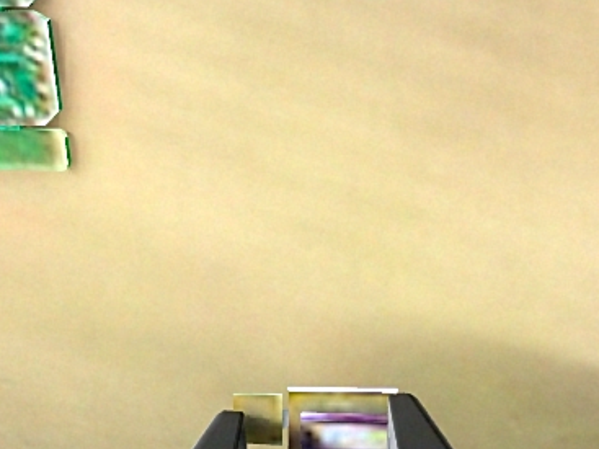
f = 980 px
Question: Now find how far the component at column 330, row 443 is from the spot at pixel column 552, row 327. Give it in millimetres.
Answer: 50

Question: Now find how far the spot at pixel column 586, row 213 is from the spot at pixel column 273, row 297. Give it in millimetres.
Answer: 49

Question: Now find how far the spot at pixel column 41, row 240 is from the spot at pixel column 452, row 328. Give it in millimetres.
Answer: 67

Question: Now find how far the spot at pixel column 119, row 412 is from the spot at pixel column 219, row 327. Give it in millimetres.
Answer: 26

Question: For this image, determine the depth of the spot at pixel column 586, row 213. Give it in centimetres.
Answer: 14.0

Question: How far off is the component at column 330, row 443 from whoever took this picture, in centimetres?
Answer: 11.3

